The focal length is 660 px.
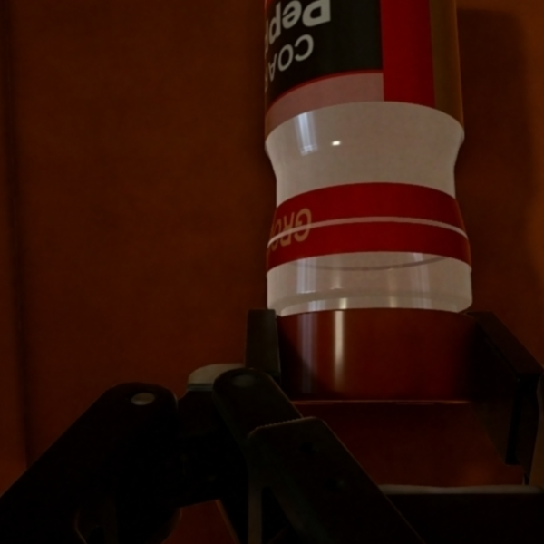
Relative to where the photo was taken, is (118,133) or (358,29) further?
(118,133)

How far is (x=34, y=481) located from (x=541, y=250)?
0.540ft

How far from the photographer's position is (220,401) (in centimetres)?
11.7

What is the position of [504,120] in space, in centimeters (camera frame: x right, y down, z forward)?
(7.4, -4.9, 21.1)

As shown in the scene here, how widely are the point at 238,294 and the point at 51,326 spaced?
56 millimetres

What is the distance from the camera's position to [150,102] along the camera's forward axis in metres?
0.210

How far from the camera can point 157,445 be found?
4.48 inches

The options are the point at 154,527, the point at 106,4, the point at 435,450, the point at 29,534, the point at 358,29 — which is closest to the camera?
the point at 29,534

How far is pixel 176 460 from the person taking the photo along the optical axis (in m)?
0.118

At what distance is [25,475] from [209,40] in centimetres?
16.0

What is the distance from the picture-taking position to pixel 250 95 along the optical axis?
21.1cm

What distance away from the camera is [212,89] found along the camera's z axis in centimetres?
21.2

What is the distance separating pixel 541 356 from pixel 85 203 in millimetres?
146

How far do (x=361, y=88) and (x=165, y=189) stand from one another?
76 mm

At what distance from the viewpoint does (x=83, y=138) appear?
0.207m

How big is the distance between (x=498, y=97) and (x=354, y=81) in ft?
0.261

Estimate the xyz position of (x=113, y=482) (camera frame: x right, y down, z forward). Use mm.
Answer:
(-24, 32, 100)

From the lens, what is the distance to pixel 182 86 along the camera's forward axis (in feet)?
0.694

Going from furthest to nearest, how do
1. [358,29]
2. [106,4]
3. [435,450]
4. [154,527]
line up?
[106,4]
[435,450]
[358,29]
[154,527]

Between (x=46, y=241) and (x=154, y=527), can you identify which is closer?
(x=154, y=527)

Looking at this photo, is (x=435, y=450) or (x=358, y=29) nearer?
(x=358, y=29)

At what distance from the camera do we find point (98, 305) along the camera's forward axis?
0.646 feet

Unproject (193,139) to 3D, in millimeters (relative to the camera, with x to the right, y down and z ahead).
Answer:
(-25, -42, 208)
